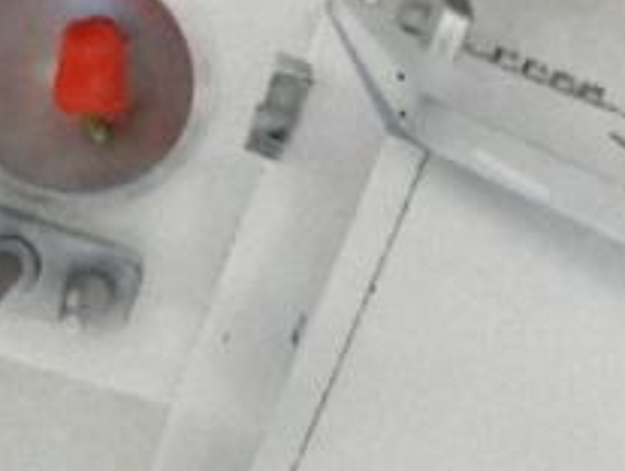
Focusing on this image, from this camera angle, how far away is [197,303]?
1.935 ft

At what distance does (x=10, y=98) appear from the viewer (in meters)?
0.580

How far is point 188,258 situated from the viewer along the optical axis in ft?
1.902

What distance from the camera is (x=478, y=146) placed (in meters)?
0.156

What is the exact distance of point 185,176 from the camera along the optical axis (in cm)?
56.2

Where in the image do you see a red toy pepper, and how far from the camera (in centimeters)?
[104, 73], 55.9 centimeters

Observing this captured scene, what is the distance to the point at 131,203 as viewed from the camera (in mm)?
567

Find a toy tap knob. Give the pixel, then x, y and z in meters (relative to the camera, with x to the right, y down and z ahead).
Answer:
(73,303), at (-0.136, 0.038, 0.528)

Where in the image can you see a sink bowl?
[1,43]

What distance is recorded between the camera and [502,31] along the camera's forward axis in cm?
97.4
